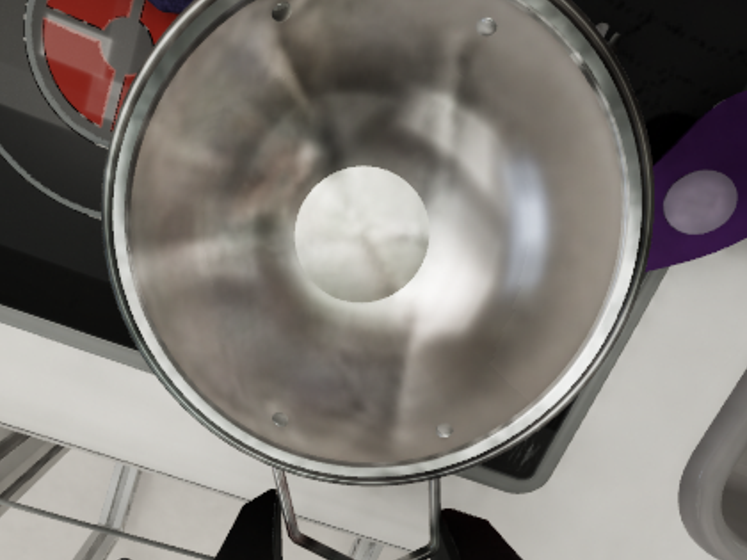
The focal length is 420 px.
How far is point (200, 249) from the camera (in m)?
0.094
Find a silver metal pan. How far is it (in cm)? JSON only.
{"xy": [329, 248], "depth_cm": 10.5}
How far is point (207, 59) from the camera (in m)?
0.074
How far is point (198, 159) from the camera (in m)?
0.087
